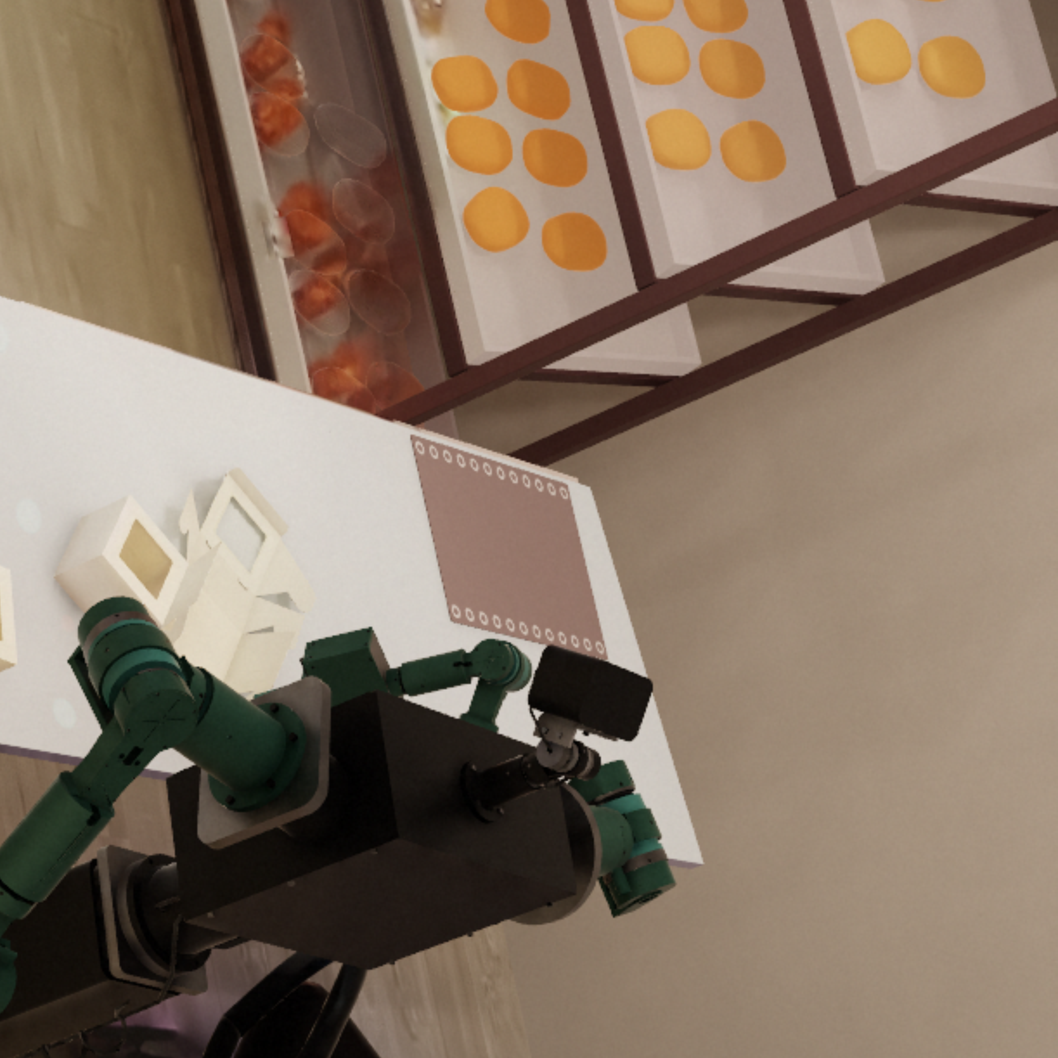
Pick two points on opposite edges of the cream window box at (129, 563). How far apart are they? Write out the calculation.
Actual span ≈ 14.5 cm
Opposite edges: (71, 536), (178, 587)
Span in pixels = √((178 − 71)² + (587 − 536)²) = 119 px
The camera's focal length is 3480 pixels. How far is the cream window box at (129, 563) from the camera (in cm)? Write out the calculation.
Distance = focal length × actual span ÷ span in pixels = 3480 × 14.5 ÷ 119 = 424.0 cm
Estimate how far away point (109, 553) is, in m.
4.201
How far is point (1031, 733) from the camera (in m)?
5.828
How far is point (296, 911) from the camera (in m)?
3.618
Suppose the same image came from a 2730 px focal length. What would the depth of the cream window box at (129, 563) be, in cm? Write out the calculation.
Distance = focal length × actual span ÷ span in pixels = 2730 × 14.5 ÷ 119 = 332.6 cm
